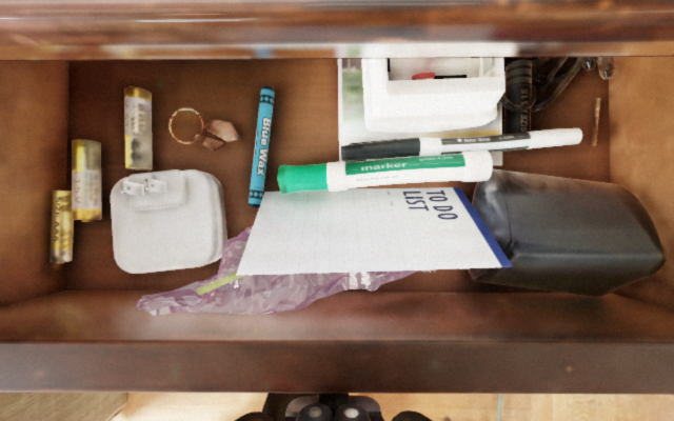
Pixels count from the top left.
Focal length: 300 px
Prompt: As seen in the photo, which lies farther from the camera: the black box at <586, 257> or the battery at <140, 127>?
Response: the battery

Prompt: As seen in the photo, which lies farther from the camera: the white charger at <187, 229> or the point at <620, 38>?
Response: the white charger at <187, 229>

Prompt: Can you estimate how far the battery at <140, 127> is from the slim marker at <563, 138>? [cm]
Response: roughly 25 centimeters

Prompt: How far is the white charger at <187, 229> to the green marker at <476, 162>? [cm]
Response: roughly 17 centimeters

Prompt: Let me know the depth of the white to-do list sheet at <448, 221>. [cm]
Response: roughly 16 centimeters

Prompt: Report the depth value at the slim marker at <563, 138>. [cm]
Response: roughly 17 centimeters

